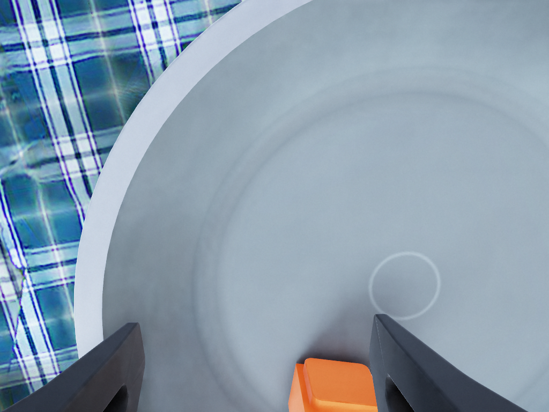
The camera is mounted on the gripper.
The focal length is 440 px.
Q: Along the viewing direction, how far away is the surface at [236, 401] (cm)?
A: Approximately 18.1 centimetres
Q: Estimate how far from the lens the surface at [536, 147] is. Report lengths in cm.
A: Approximately 16.9 centimetres
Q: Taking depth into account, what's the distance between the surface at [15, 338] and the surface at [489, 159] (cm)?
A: Approximately 19.9 centimetres
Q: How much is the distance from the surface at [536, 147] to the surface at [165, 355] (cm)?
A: Approximately 15.8 centimetres
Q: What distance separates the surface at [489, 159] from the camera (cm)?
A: Approximately 16.9 centimetres
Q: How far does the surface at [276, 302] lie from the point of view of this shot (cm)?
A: Approximately 17.7 centimetres
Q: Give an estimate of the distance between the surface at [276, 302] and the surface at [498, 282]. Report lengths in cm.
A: Approximately 9.1 centimetres
